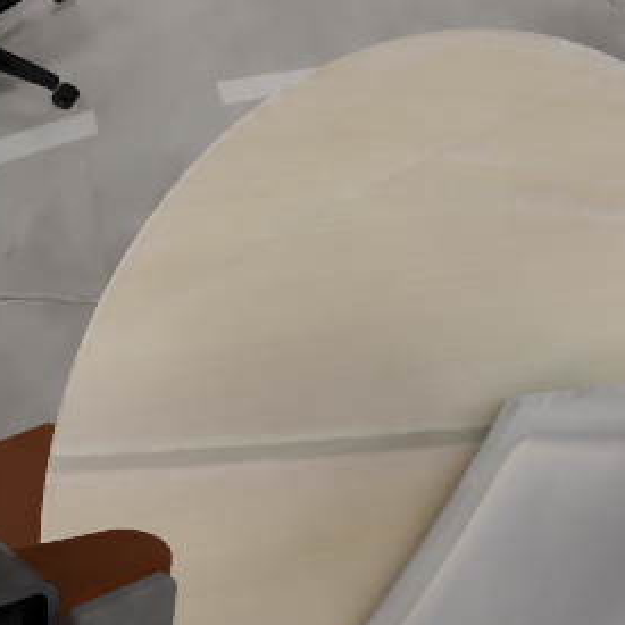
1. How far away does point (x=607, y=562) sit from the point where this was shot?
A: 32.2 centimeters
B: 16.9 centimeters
B: 16.9 centimeters
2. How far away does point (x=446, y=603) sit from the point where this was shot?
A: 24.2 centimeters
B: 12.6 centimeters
A: 24.2 centimeters
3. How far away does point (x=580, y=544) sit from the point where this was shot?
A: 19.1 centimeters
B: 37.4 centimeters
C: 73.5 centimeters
A: 19.1 centimeters
